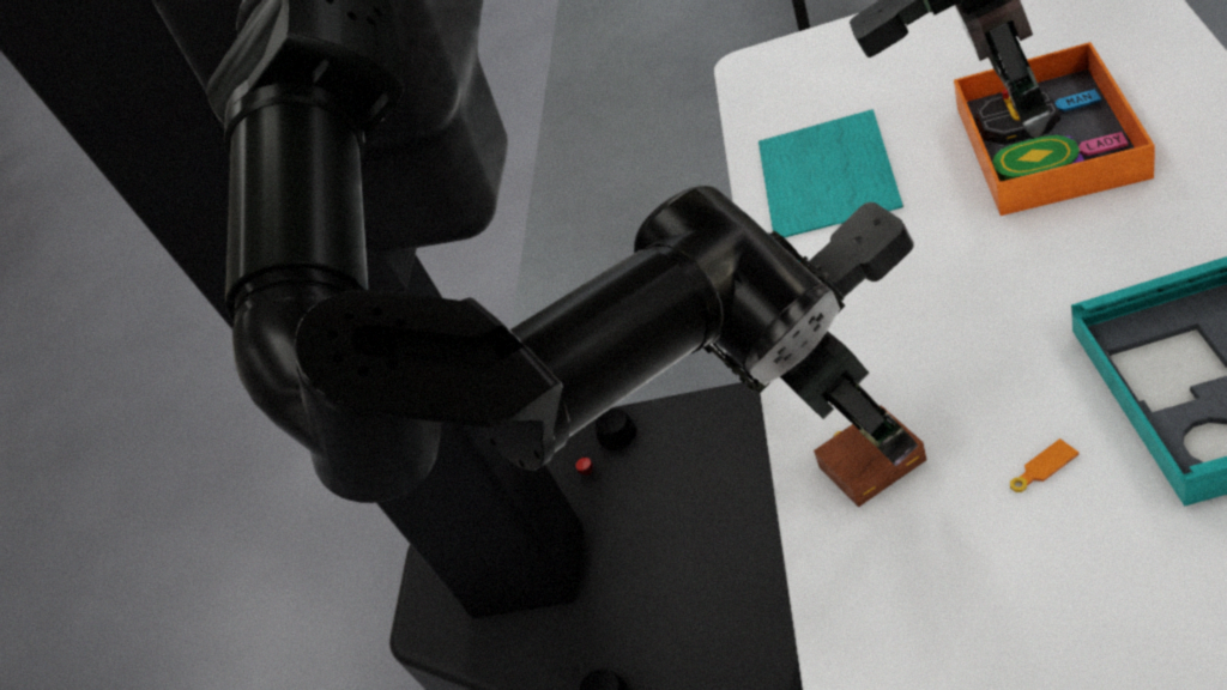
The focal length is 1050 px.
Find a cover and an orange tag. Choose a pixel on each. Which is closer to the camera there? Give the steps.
Cover: pixel (821, 170), depth ≈ 131.9 cm
Orange tag: pixel (1062, 454), depth ≈ 93.2 cm
Depths: 93.2 < 131.9
Closer: orange tag
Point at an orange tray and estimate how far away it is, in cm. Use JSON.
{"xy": [1129, 164], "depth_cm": 111.5}
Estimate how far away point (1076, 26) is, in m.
1.35
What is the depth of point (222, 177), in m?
1.02
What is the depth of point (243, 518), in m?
2.40
